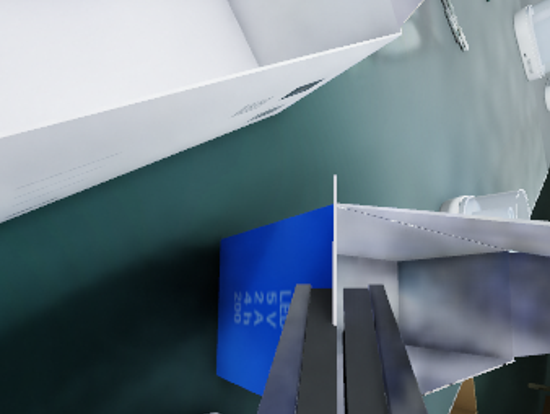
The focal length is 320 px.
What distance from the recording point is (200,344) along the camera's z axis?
7.63 inches

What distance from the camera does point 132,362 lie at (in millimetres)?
173

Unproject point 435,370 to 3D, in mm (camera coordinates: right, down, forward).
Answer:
(106, 107, 173)

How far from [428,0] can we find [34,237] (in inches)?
21.53

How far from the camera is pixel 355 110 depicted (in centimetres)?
33.2

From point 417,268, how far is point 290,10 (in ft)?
0.732

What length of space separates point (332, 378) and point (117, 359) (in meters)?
0.150

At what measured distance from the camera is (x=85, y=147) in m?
0.109

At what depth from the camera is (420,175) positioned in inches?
15.50

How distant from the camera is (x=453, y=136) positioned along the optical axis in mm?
475

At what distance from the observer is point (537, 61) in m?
0.798

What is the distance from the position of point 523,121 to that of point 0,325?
1020 mm

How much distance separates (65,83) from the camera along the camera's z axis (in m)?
0.189

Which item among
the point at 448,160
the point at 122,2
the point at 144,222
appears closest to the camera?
the point at 144,222

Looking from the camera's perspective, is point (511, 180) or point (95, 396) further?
point (511, 180)

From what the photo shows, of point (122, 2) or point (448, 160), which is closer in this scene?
point (122, 2)

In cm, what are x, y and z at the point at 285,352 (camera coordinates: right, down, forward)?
(0.3, 3.3, 6.6)
